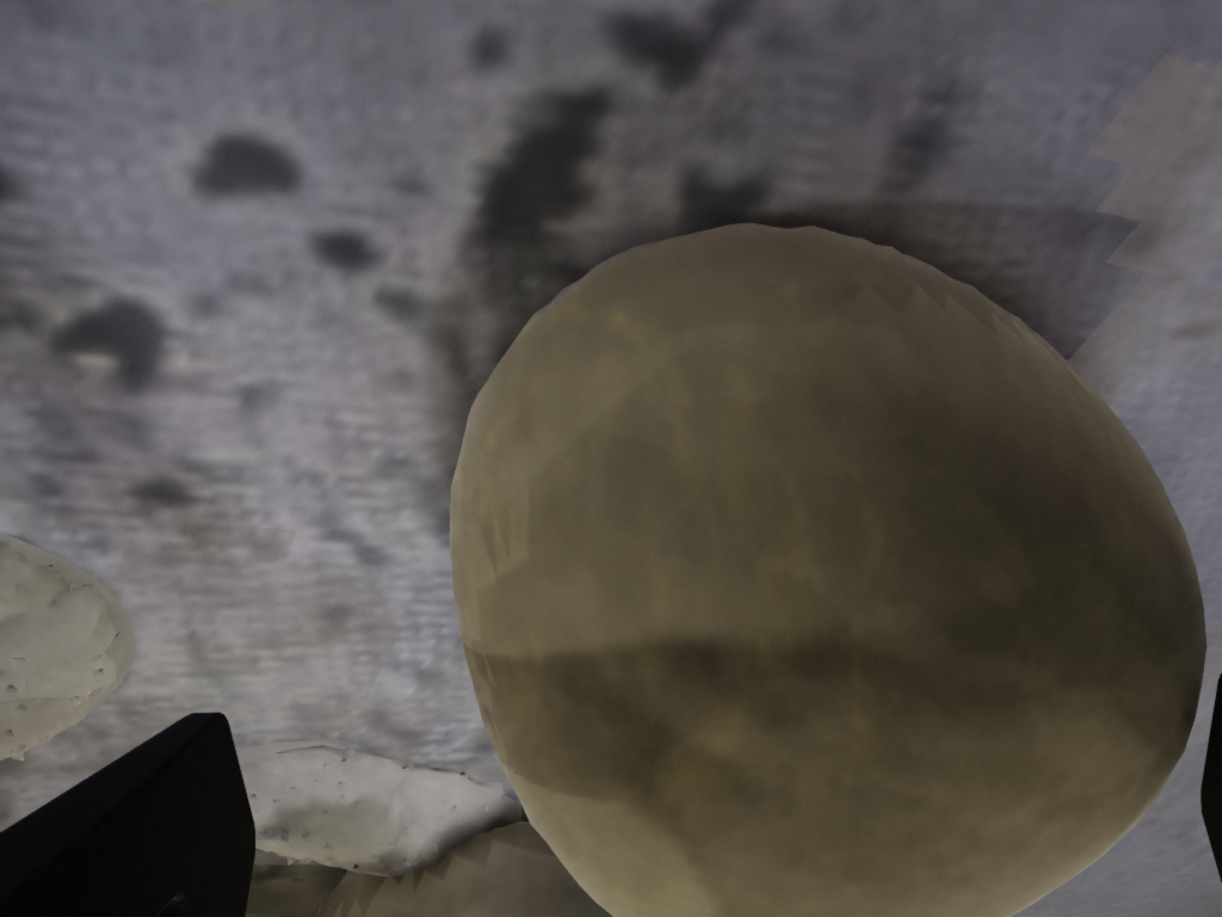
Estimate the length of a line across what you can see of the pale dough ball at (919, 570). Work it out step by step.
True size: about 5.5 cm
Opposite edges: (452, 570), (1196, 570)
Apparent size = 1196 - 452 = 744 px
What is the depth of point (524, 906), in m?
0.176
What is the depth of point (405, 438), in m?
0.125
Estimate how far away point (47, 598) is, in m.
0.132
